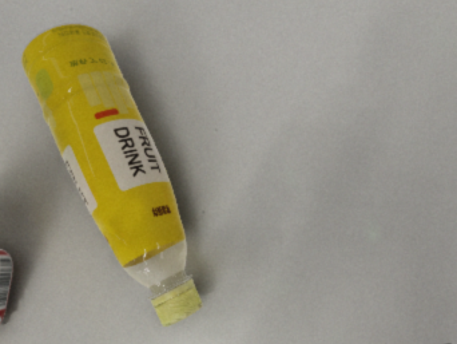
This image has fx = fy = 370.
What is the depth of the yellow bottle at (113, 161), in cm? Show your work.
Real size ≈ 20.1 cm
Endpoints: (52, 26), (175, 297)
Size in pixels = sqrt((175 - 52)^2 + (297 - 26)^2) = 298 px
Depth = focal length * real size / size in pixels = 370 * 20.1 / 298 = 25.0 cm
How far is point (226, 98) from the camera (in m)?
0.31
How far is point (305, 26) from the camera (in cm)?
31.7
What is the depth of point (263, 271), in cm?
27.0
